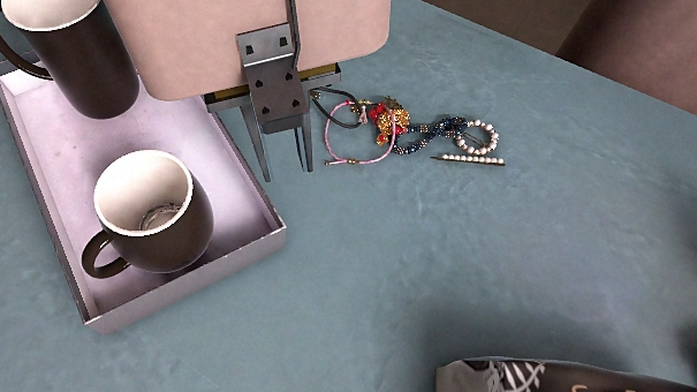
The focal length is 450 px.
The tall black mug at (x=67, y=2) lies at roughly 16.0 in from the camera.
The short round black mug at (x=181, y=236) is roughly 3.3 in across.
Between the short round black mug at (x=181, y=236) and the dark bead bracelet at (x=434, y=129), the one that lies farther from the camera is the dark bead bracelet.
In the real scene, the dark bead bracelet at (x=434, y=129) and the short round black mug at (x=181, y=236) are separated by 10.1 in, point to point.
